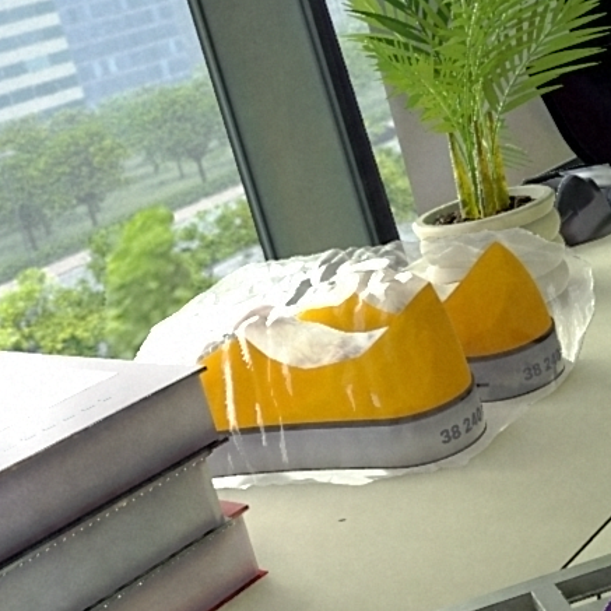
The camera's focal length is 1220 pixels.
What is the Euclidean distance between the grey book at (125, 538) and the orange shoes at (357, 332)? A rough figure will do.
18 cm

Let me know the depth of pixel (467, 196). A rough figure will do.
87 cm

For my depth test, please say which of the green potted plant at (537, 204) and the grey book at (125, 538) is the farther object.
the green potted plant

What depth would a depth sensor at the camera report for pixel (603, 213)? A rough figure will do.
99 cm

